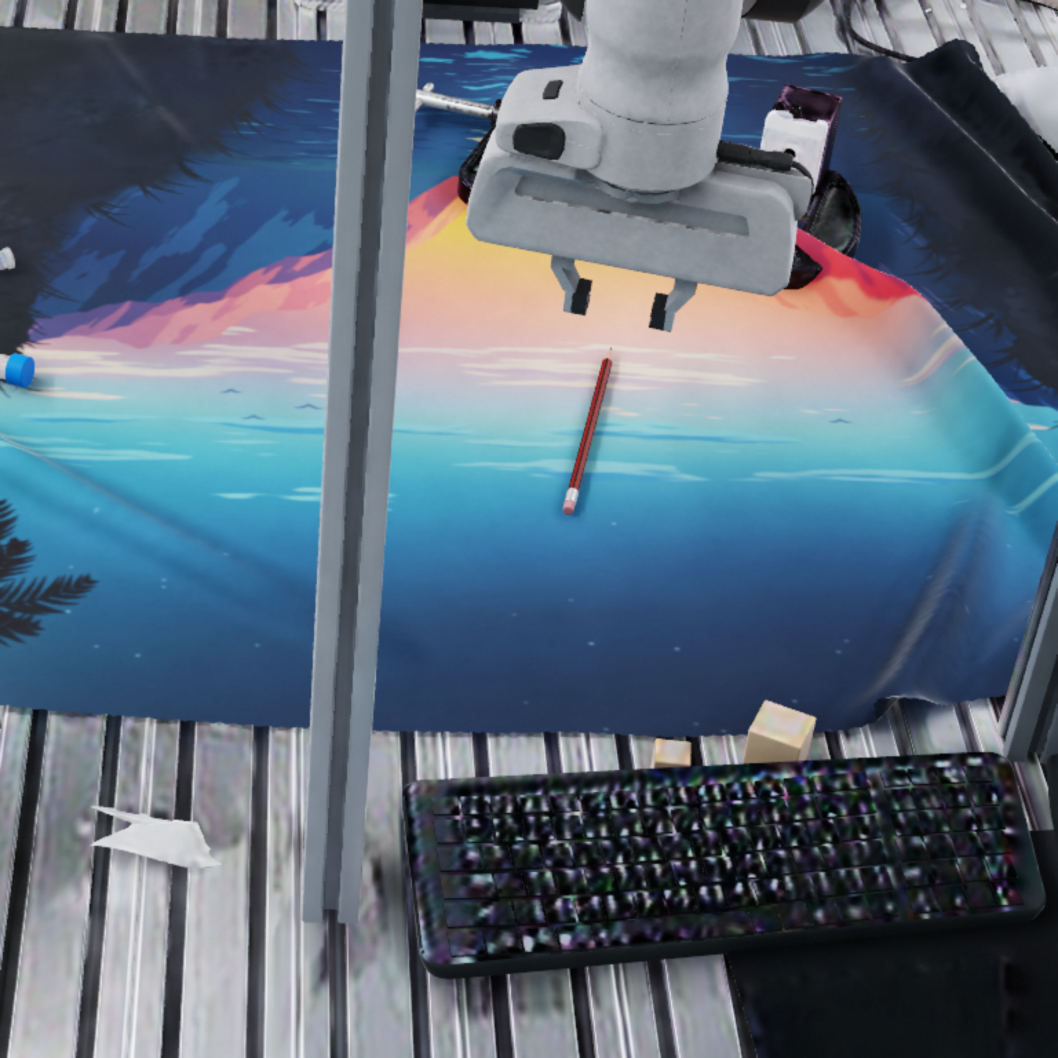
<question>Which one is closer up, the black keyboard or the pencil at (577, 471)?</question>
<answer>The black keyboard</answer>
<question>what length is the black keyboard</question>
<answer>Approximately 0.34 metres</answer>
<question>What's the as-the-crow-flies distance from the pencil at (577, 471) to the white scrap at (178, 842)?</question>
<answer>Approximately 0.40 metres</answer>
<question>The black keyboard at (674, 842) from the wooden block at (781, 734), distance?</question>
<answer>Approximately 0.10 metres</answer>
